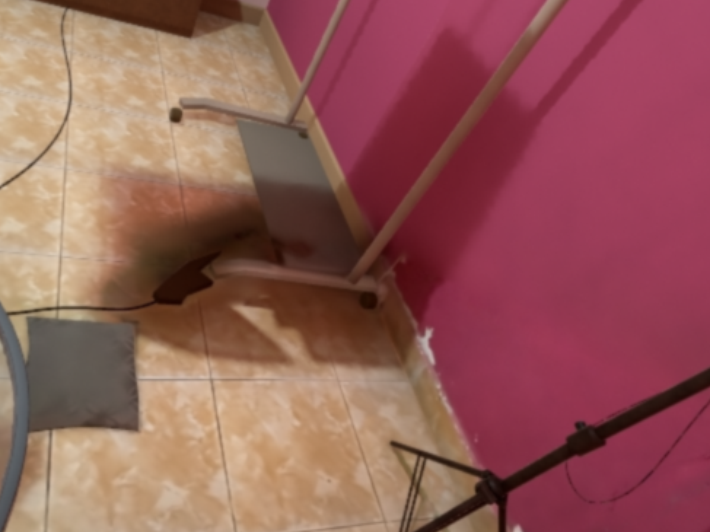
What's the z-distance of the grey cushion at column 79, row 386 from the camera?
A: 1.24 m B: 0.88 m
A
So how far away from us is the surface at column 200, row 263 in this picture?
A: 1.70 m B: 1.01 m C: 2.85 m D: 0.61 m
A
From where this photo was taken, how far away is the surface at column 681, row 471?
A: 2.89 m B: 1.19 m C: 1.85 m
B
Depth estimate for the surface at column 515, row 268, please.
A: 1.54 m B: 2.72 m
A
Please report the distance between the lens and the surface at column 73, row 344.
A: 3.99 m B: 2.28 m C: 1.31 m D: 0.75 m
C
